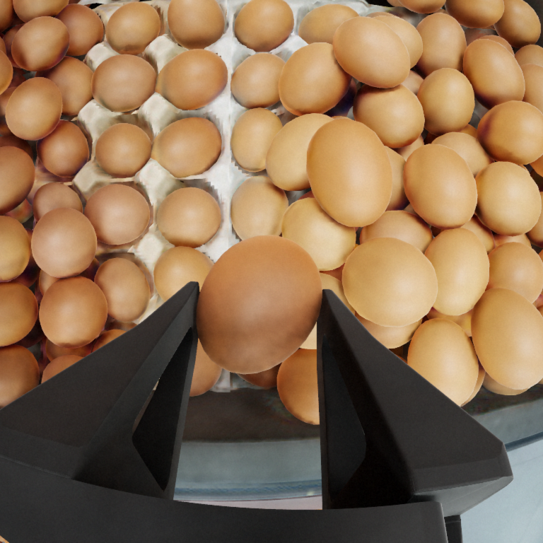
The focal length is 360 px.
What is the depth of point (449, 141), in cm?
19.9
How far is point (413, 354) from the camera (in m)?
0.183
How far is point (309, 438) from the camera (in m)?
0.185
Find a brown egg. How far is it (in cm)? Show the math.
Pixel: (252, 288)
Endpoints: (226, 369), (290, 240)
Apparent size = √((290 - 226)² + (369 - 240)²) = 144 px
Actual size ≈ 4.3 cm
Depth = focal length × actual size / apparent size = 360 × 4.3 / 144 = 10.8 cm
